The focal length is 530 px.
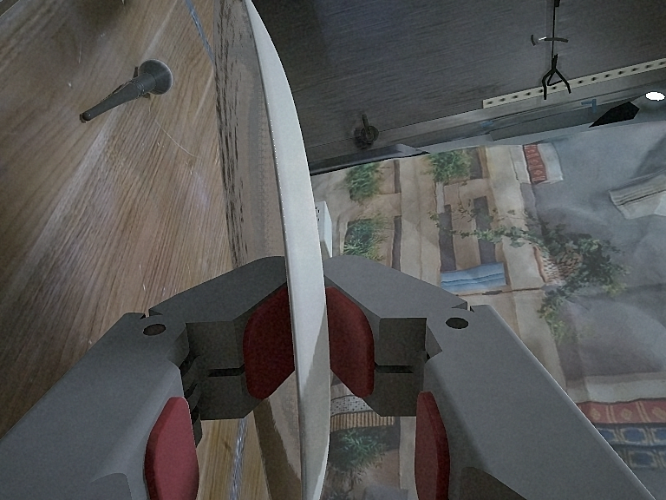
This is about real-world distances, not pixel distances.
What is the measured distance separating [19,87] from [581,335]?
2.732 ft

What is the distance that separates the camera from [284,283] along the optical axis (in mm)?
168

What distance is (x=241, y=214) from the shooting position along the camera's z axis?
0.360m

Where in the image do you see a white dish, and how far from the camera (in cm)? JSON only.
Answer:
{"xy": [265, 144], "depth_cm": 24.6}

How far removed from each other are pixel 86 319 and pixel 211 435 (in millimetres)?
220

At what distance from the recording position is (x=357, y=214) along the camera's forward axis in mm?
1268

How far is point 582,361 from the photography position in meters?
0.832

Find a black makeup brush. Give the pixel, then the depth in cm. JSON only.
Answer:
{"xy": [153, 69], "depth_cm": 53.5}

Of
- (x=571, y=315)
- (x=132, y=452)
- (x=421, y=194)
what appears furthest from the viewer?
(x=421, y=194)

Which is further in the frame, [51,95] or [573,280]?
[573,280]

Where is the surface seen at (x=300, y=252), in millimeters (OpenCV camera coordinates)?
(-9, 1, 141)

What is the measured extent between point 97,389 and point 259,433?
0.741ft

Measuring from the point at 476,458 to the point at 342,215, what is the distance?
3.956ft

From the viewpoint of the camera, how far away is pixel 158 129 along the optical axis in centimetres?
56.8

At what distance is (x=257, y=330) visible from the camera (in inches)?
6.06

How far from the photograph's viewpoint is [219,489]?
548 millimetres

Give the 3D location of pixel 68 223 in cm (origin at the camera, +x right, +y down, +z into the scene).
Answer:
(-19.6, -2.0, 39.3)

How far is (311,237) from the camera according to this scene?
152mm

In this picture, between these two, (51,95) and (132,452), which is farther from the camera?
(51,95)
